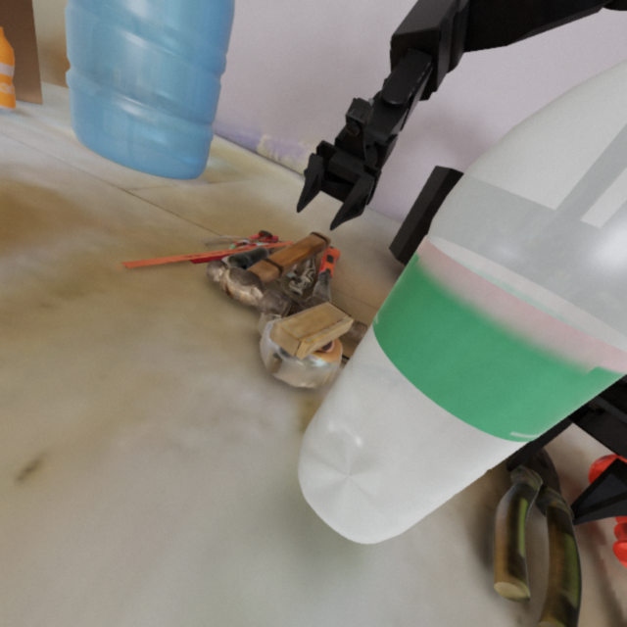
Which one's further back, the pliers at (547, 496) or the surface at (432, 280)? the pliers at (547, 496)
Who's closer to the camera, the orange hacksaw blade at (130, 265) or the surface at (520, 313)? the surface at (520, 313)
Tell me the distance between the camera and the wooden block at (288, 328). 239 mm
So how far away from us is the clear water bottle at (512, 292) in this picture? 82 mm
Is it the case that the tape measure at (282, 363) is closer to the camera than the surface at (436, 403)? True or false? false
